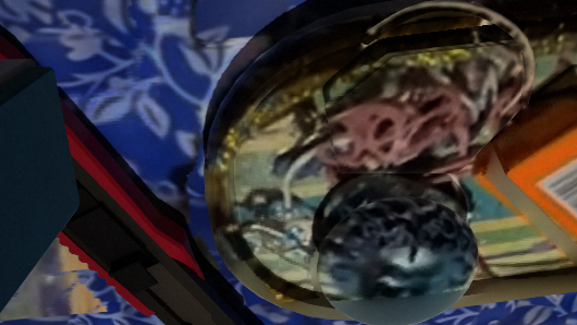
| lateral gap from the jaws to the point at (414, 107) (inches; count left as positive) | -1 |
| Euclidean distance to the dark rounded ball at pixel (403, 269) from fingertips (inches) | 4 |
| distance from fingertips to the point at (224, 238) (inches) | 5 |
| the point at (396, 124) left or right of hand | right |
